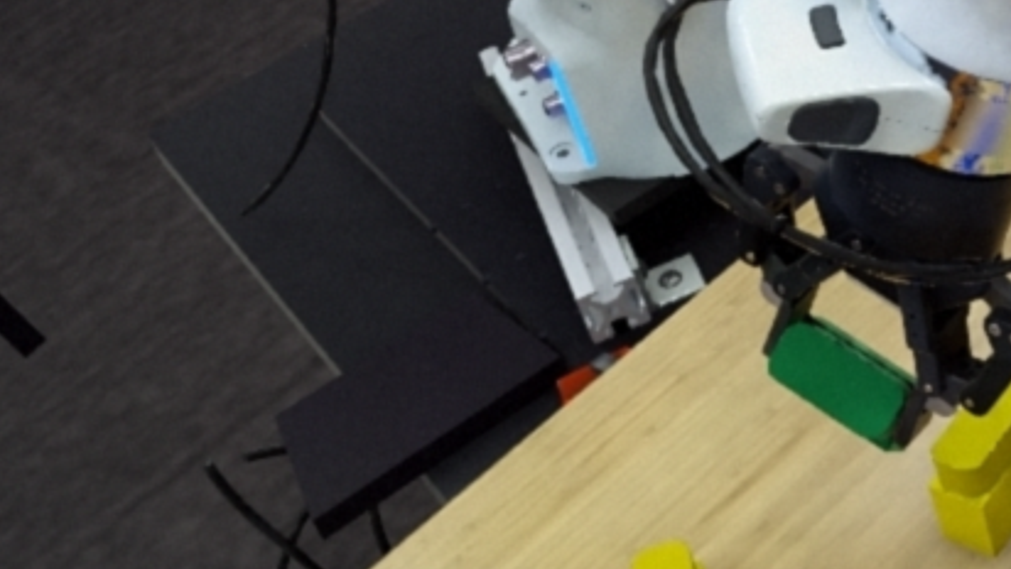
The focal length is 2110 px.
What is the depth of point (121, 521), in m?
2.365
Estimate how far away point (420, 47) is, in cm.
160.5
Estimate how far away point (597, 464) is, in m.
1.124
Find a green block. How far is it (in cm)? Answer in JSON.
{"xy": [857, 386], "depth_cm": 88.4}
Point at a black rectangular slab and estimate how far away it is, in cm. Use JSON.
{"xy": [438, 408], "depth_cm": 128.4}
